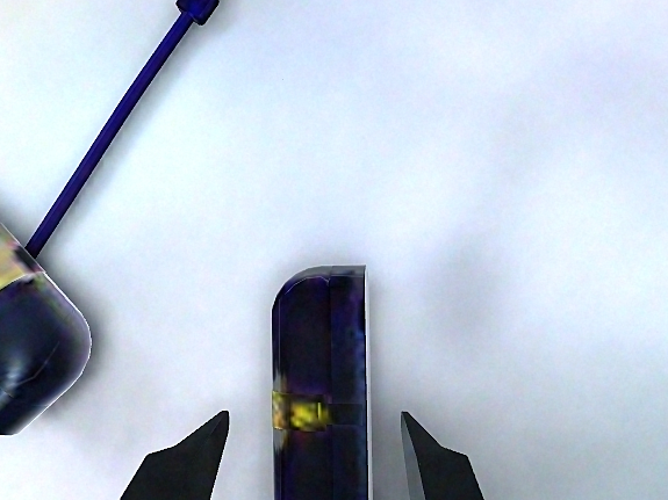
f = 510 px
Question: Find the distance between pixel (399, 318) and the camera. No need to be exact. Tell me briefly.
Answer: About 0.19m from the camera.

Question: Find the distance between pixel (479, 306) and the camera. No need to be exact. Tell me briefly.
Answer: About 0.18m from the camera.

Question: Find the distance between pixel (220, 172) and the camera. No need to be exact. Tell me briefly.
Answer: About 0.19m from the camera.

Question: Find the distance between pixel (76, 189) and the camera. No need to be exact. Tell me briefly.
Answer: About 0.19m from the camera.

Question: Find the distance between pixel (310, 227) and the camera. No need to be exact. Tell me briefly.
Answer: About 0.19m from the camera.

Question: Find the distance between pixel (658, 289) and the camera. No need to be exact. Tell me briefly.
Answer: About 0.18m from the camera.

Question: How far is pixel (1, 129) to pixel (310, 227)? No need to be exact. Tell me briefly.
Answer: My estimate is 0.12m.

